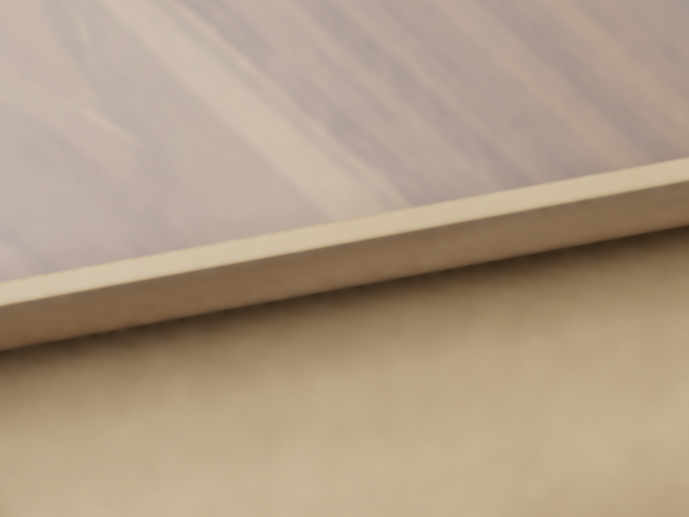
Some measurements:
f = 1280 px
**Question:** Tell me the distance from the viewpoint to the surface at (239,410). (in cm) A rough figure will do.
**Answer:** 22 centimetres.

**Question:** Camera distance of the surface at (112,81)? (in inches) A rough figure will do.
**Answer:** 9 inches.

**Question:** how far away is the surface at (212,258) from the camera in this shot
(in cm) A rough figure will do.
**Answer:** 16 centimetres.

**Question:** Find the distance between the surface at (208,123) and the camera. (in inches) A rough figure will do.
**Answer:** 9 inches.

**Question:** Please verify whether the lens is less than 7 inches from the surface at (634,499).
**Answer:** Nope.

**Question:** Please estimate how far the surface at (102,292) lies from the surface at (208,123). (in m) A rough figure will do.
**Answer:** 0.07 metres.

